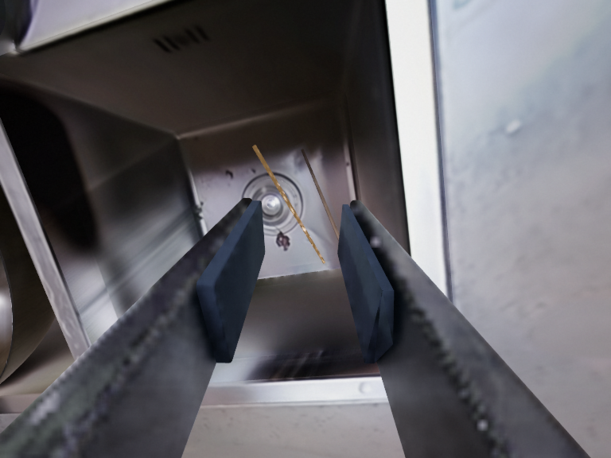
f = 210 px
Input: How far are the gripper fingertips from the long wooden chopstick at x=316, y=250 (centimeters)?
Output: Looks like 29.8 centimeters.
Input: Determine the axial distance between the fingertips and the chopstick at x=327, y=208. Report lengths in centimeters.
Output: About 26.6 centimeters.
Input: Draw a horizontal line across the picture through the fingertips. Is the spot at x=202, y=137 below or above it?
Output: In the picture, the spot at x=202, y=137 is above the fingertips.
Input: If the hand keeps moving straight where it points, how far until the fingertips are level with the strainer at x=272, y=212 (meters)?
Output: Something like 0.277 meters.
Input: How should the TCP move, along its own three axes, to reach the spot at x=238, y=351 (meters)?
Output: In the gripper's frame, the offset from the fingertips to the spot at x=238, y=351 is 0.073 meters to the left, 0.194 meters down and 0.081 meters forward.
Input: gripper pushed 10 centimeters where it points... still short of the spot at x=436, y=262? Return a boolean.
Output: False
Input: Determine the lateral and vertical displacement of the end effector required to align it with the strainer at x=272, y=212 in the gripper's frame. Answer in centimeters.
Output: It's 5.6 centimeters to the left and 10.7 centimeters down in the gripper's frame.
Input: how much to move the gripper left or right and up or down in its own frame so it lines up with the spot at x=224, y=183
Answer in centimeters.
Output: The in-plane displacement from the gripper axis to the spot at x=224, y=183 amounts to 14.1 centimeters to the left and 6.1 centimeters down.
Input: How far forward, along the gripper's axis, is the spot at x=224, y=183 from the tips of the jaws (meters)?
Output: About 0.304 meters.
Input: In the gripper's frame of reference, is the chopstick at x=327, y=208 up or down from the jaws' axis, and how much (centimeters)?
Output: In the end effector's frame, the vertical correction needed to align with the chopstick at x=327, y=208 is 9.5 centimeters down.
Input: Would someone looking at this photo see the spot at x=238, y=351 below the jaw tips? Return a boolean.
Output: True.
